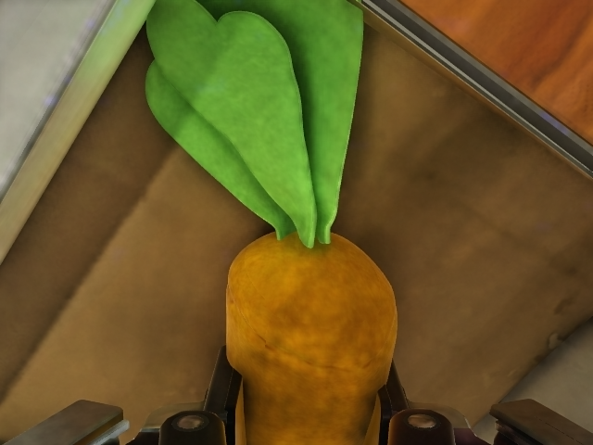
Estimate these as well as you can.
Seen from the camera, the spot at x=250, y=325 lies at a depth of 14cm.
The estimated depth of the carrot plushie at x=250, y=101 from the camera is 14cm.
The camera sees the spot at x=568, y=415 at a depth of 20cm.
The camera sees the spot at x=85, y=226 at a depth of 16cm.
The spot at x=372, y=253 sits 18cm from the camera.
